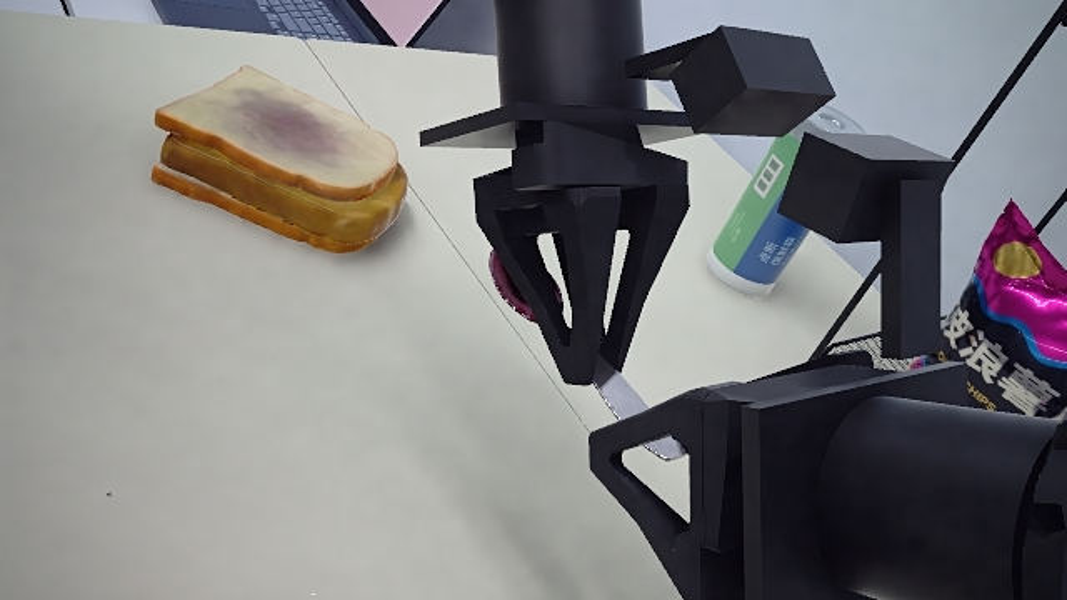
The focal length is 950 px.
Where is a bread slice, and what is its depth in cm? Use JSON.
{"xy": [277, 134], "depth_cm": 62.6}
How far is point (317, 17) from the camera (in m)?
1.265
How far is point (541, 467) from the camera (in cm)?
53.0
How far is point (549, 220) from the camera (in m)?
0.340
